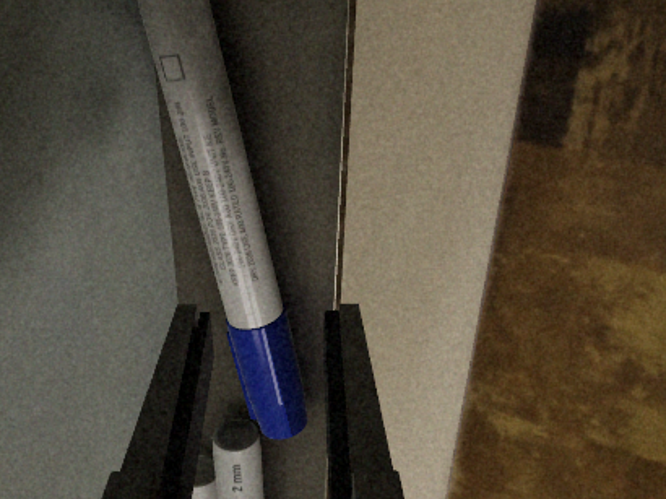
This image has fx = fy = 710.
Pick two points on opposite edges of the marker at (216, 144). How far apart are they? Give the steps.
Actual size ≈ 1.6 cm
Edge pixels: (180, 154), (241, 138)
Size in pixels = √((241 − 180)² + (154 − 138)²) = 63 px
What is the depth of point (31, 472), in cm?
18.5
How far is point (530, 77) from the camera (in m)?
0.95
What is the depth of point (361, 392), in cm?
12.4
